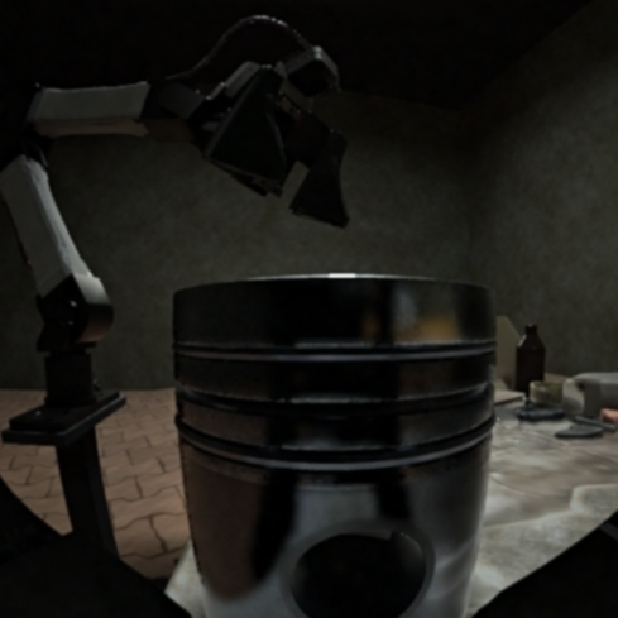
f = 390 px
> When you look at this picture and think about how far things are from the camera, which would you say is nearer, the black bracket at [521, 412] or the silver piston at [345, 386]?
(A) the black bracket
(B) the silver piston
B
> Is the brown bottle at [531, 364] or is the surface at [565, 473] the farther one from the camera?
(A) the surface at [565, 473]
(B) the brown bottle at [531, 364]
B
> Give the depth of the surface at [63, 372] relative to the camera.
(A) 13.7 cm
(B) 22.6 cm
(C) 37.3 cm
C
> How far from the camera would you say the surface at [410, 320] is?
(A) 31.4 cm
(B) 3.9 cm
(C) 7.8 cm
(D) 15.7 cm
C
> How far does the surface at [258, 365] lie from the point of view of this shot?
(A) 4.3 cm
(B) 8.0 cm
B
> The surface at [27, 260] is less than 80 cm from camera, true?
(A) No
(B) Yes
B
